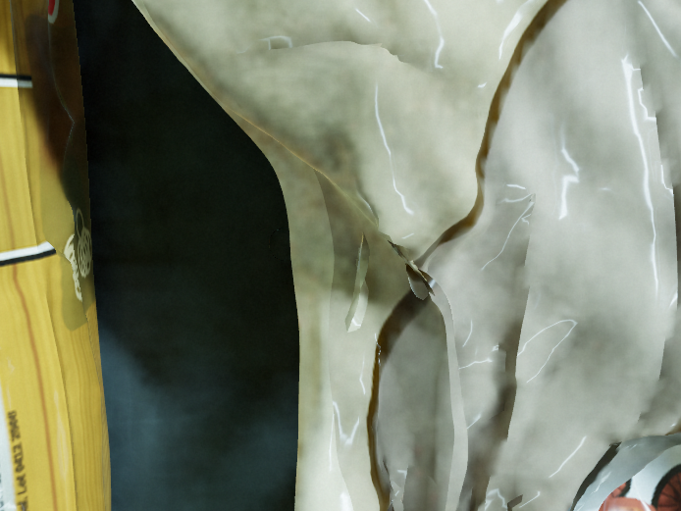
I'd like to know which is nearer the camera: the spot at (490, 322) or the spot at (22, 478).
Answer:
spot at (490, 322)
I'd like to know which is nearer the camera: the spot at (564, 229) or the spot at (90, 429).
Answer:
spot at (564, 229)
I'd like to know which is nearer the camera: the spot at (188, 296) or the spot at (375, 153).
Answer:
spot at (375, 153)
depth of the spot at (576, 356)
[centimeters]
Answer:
10.7
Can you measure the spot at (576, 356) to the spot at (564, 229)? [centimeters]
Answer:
1.9
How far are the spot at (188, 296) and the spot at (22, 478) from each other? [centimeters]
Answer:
5.6
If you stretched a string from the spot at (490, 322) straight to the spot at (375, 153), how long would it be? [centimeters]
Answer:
3.7
